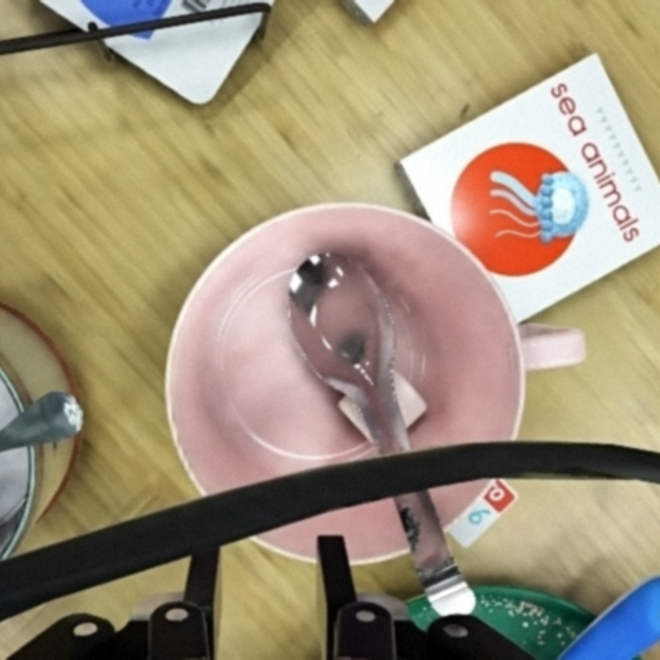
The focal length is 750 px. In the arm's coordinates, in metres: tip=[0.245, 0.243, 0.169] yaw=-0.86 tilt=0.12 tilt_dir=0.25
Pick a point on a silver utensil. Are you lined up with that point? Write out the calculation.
Silver utensil: pixel (351, 337)
Going straight down, the gripper lands at: (249, 461)
Offset right in the image ≈ 0.044 m
Offset up in the image ≈ 0.056 m
Image right, in the arm's axes = (cos(yaw), sin(yaw)) = (cos(-0.86), sin(-0.86)) = (0.652, -0.758)
Image up, in the arm's axes = (-sin(yaw), cos(yaw)) = (0.758, 0.652)
Move = offset right × image right + offset up × image up = 0.044 × (0.652, -0.758) + 0.056 × (0.758, 0.652) = (0.071, 0.003) m
Target = tip + move = (0.245, 0.243) + (0.071, 0.003) = (0.316, 0.246) m
Distance to move = √(0.071² + 0.003²) = 0.071 m
Lined up (within 0.02 m)? 0.071 ≥ 0.02, so no
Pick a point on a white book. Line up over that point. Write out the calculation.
White book: pixel (538, 184)
Going straight down, the gripper lands at: (249, 461)
Offset right in the image ≈ 0.129 m
Offset up in the image ≈ 0.122 m
Image right, in the arm's axes = (cos(yaw), sin(yaw)) = (cos(-0.86), sin(-0.86)) = (0.652, -0.758)
Image up, in the arm's axes = (-sin(yaw), cos(yaw)) = (0.758, 0.652)
Move = offset right × image right + offset up × image up = 0.129 × (0.652, -0.758) + 0.122 × (0.758, 0.652) = (0.177, -0.018) m
Target = tip + move = (0.245, 0.243) + (0.177, -0.018) = (0.422, 0.225) m
Distance to move = √(0.177² + (-0.018)²) = 0.178 m
Lined up already (within 0.02 m)? 0.178 ≥ 0.02, so no
